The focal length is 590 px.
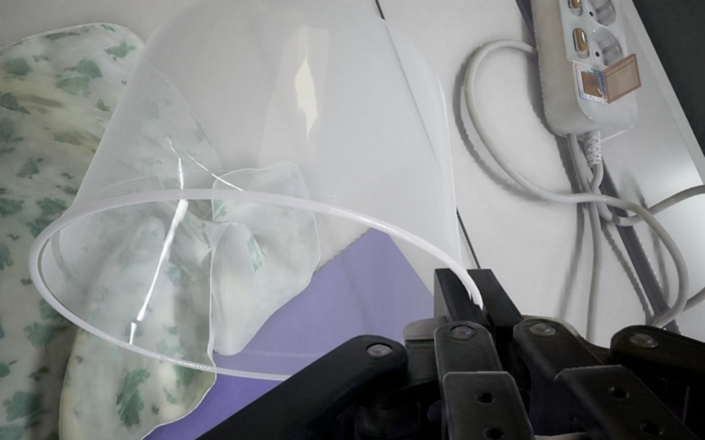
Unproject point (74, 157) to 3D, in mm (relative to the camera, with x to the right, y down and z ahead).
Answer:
(-136, -30, 289)

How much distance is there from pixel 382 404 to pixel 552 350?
0.04 metres

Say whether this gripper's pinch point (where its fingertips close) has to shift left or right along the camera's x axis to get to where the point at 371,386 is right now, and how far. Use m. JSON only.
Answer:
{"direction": "left", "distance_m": 0.028}

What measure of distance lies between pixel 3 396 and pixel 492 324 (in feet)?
0.85

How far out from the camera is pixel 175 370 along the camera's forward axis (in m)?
0.31

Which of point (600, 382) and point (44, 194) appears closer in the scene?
point (600, 382)

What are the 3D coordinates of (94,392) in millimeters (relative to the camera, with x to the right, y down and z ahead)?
(-123, 83, 282)

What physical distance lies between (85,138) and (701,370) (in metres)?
0.30

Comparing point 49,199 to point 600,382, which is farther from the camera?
point 49,199

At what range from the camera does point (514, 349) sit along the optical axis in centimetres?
12.8

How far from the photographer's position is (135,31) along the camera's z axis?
0.37 metres

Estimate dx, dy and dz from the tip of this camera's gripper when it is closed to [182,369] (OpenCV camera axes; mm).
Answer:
(-122, 57, 146)

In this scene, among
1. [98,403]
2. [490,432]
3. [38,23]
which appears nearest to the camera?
[490,432]

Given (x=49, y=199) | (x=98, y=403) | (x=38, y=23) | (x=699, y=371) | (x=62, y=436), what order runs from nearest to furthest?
(x=699, y=371) → (x=62, y=436) → (x=98, y=403) → (x=49, y=199) → (x=38, y=23)

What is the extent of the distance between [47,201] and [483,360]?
0.27 m

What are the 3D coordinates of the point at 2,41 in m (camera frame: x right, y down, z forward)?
(-0.196, -0.100, 0.330)

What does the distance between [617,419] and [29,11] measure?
0.37m

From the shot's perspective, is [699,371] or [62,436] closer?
[699,371]

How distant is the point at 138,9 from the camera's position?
37.1 centimetres

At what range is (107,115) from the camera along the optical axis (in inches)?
13.41

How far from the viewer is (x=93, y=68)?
347 mm

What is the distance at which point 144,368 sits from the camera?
1.008ft

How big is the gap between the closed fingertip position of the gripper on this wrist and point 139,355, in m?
0.21

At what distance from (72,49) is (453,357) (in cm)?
31.9

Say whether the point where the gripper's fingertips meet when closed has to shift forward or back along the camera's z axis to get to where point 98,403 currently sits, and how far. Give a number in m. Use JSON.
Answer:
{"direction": "forward", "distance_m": 0.114}

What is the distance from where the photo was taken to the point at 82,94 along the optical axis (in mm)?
337

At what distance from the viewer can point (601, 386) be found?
9.5cm
